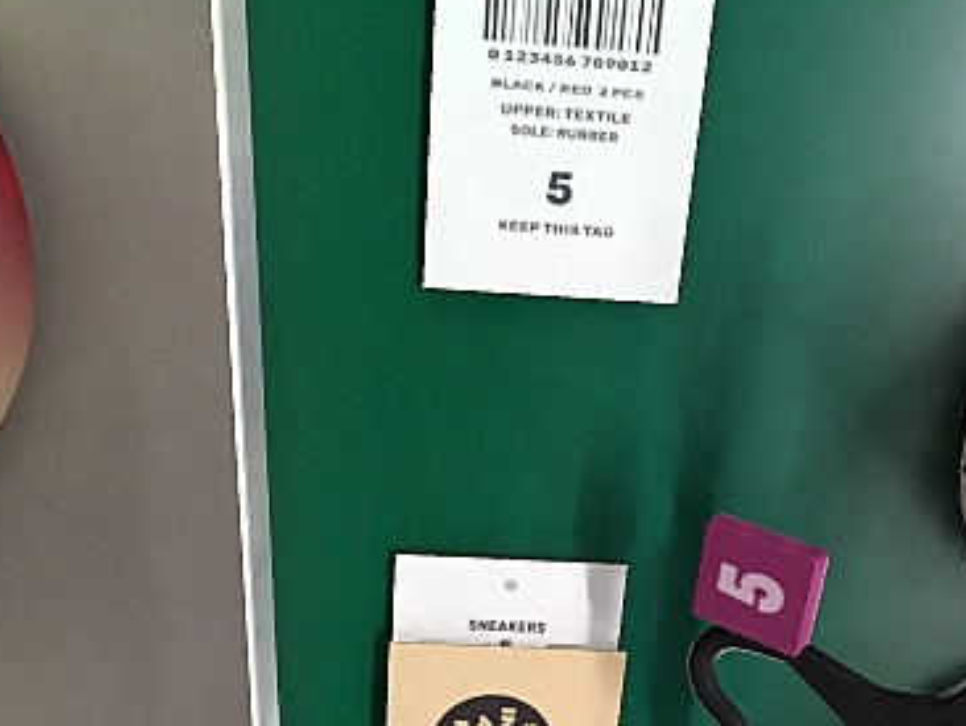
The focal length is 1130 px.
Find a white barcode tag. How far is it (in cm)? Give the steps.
Location: (529, 117)
Endpoints: (436, 25), (707, 52)
Span in pixels = sqrt((707 - 436)**2 + (52 - 25)**2) = 272 px
True span ~ 4.6 cm
Depth = focal length * true span / span in pixels = 1130 * 4.6 / 272 = 19.1 cm
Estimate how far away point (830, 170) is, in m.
0.202
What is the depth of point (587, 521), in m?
0.226
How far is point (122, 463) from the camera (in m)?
0.195
